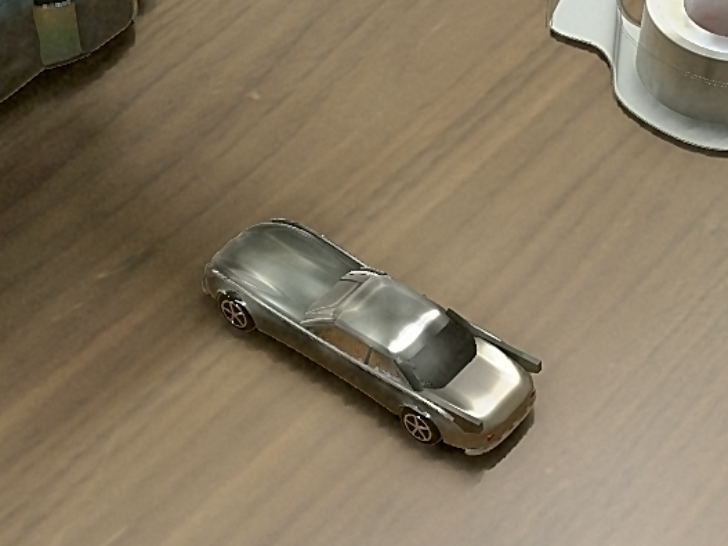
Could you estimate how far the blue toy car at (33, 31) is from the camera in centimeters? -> 42.6 cm.
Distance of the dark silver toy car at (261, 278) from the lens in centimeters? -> 39.1 cm.
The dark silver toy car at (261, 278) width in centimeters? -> 2.5 cm.
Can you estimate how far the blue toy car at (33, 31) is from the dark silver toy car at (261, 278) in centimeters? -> 9.4 cm.
